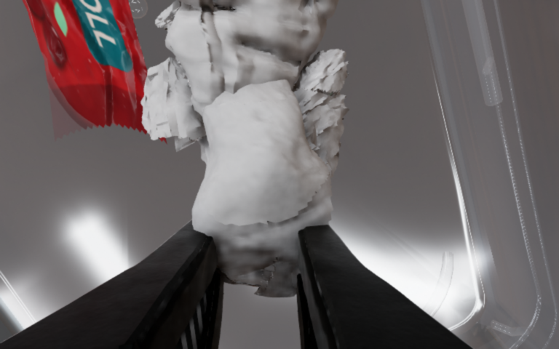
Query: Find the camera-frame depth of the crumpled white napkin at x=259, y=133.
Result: 7.6 centimetres.
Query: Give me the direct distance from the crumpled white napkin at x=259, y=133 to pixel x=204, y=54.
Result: 1.6 centimetres.
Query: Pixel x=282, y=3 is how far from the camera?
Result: 7.8 centimetres.
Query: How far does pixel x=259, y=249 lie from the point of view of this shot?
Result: 8.9 centimetres.
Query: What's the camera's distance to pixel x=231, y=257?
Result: 9.2 centimetres.
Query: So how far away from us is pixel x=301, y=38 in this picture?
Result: 8.4 centimetres.
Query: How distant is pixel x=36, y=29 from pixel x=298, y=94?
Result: 7.6 centimetres.
